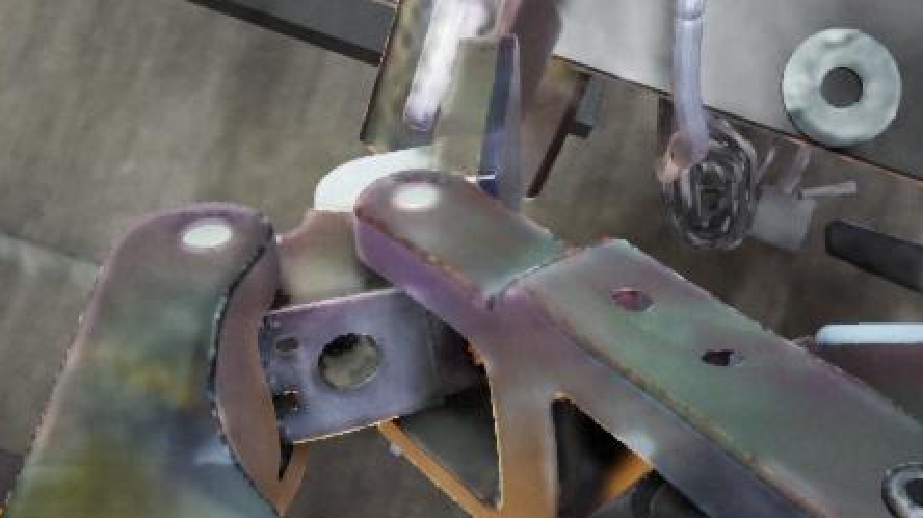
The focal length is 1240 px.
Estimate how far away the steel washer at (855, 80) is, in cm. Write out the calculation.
Actual size ≈ 2.1 cm
Edges: (788, 114), (895, 61)
Apparent size = sqrt((895 - 788)^2 + (114 - 61)^2) = 119 px
Depth = focal length * actual size / apparent size = 1240 * 2.1 / 119 = 21.9 cm
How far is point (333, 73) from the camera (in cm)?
107.2
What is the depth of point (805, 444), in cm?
7.8
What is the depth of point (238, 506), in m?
0.079
